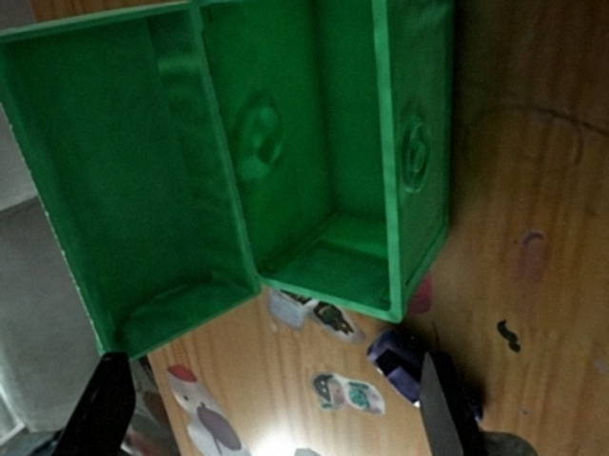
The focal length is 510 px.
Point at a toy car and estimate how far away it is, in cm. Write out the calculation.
Pixel: (403, 366)
Edge pixels: (387, 380), (421, 350)
Size in pixels = √((421 - 387)² + (380 - 350)²) = 45 px
True size ≈ 2.8 cm
Distance = focal length × true size / size in pixels = 510 × 2.8 / 45 = 31.7 cm
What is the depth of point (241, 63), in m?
0.213
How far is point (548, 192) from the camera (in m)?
0.227
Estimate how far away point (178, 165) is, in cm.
22.1
